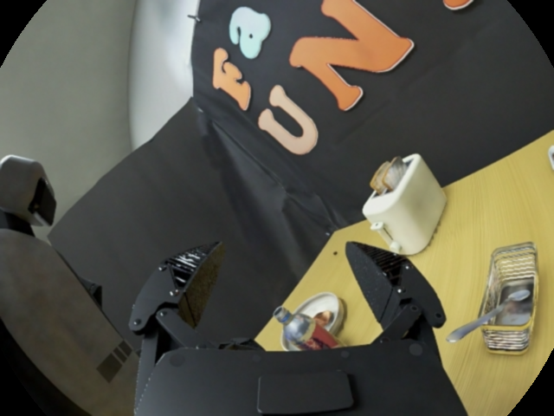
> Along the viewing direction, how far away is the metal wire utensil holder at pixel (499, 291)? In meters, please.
Maybe 0.179 m.
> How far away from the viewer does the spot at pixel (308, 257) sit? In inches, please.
Around 60.4 in.
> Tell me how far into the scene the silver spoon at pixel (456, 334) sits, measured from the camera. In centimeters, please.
Maybe 12.8 cm.
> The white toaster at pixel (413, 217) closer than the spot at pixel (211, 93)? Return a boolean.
true
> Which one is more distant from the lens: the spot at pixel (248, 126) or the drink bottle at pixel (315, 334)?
I'd go with the spot at pixel (248, 126).
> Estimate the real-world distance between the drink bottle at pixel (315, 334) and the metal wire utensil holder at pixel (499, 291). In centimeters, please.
Estimated: 33.2 cm.
